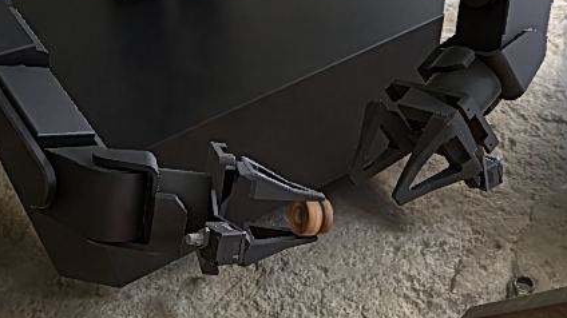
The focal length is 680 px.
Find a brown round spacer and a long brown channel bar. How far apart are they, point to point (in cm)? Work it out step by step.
Brown round spacer: pixel (320, 222), depth ≈ 58.1 cm
Long brown channel bar: pixel (523, 311), depth ≈ 66.0 cm
Difference in the image plane ≈ 22.8 cm
Depth difference = 66.0 − 58.1 = 7.9 cm
Distance = √(difference in the image plane² + depth difference²) = √(22.8² + 7.9²) = 24.1 cm
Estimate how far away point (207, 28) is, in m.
0.852
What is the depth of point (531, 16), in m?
0.603
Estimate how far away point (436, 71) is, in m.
0.620
